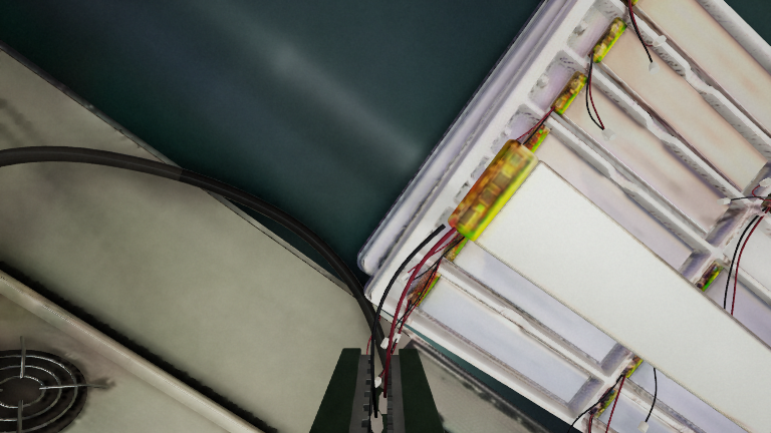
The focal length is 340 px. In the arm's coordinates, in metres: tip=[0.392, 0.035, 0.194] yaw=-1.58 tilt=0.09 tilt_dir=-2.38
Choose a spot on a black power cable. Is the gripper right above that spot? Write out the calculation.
Black power cable: pixel (57, 154)
Spot straight below the gripper: (370, 263)
Gap right in the picture ≈ -0.140 m
Gap up in the picture ≈ 0.062 m
Picture right, in the arm's axes = (cos(yaw), sin(yaw)) = (cos(-1.58), sin(-1.58)) = (-0.009, -1.000)
Picture up, in the arm's axes = (-sin(yaw), cos(yaw)) = (1.000, -0.009)
Move = gap right * picture right + gap up * picture up = -0.140 * (-0.009, -1.000) + 0.062 * (1.000, -0.009) = (0.063, 0.139) m
New position = tip + move = (0.392, 0.035) + (0.063, 0.139) = (0.455, 0.174) m
Length of the move = sqrt(0.063^2 + 0.139^2) = 0.153 m
Lined up (within 0.02 m)? 0.153 >= 0.02, so no
